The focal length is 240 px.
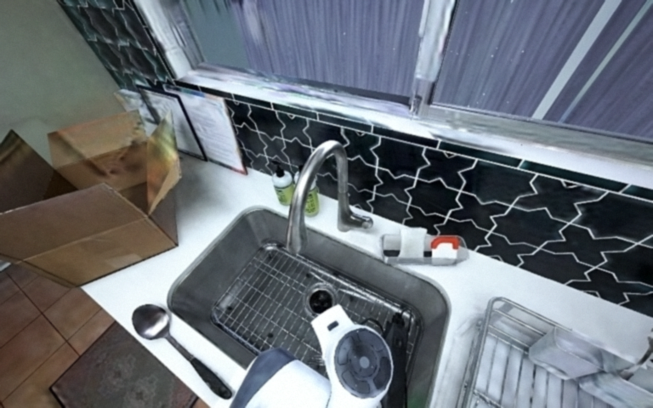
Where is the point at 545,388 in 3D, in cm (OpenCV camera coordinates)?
(43.6, 36.7, 48.0)

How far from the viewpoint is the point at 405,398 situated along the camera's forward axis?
44.0cm

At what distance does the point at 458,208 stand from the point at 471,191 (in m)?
0.068

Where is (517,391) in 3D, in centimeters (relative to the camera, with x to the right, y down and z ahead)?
(37.8, 37.1, 47.7)

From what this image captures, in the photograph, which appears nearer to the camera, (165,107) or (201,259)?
(201,259)

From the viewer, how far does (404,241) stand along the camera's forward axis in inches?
25.97

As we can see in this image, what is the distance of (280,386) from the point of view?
29.4 centimetres

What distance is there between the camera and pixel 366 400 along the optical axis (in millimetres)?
262

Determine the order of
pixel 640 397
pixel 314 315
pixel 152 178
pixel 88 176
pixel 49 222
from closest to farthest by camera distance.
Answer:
1. pixel 640 397
2. pixel 49 222
3. pixel 152 178
4. pixel 314 315
5. pixel 88 176

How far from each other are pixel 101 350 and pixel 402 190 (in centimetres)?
196.3

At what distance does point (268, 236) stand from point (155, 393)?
1.136 m

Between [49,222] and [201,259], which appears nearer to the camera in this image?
[49,222]

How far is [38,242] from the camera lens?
57.8 cm

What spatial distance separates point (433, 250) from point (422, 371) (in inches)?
12.36

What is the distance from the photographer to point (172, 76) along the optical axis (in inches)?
32.93

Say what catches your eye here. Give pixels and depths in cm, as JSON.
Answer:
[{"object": "faucet spout", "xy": [297, 212], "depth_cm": 43.4}, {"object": "utensil holder", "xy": [605, 384], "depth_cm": 42.6}, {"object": "sink bottom grid", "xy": [286, 292], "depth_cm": 89.1}, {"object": "brown cardboard box", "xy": [82, 213], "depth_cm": 57.1}, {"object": "metal dish rack", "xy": [483, 331], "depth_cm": 46.2}]

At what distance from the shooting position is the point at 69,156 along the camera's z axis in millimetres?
855

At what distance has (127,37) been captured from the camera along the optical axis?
0.807 m
